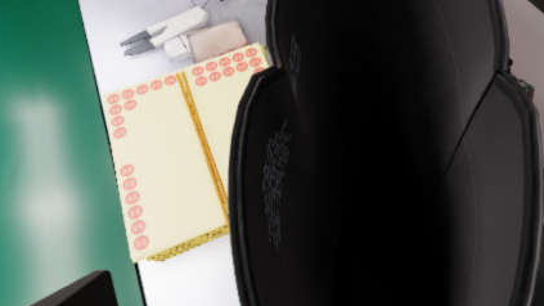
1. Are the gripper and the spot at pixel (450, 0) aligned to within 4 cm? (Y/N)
N
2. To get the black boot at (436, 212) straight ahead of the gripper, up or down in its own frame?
Go down.
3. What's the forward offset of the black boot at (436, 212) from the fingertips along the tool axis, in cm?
Close to 6.6 cm.
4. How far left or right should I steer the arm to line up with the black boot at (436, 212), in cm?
Approximately 3.4 cm right.
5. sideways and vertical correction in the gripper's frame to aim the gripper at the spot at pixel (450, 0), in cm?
Move 3.2 cm right and 5.2 cm up.
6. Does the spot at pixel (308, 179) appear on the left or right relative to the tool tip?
I'm going with left.
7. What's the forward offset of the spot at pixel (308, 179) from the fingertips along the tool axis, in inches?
That'd be 2.3 in.
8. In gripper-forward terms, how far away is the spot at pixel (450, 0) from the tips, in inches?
Close to 2.6 in.
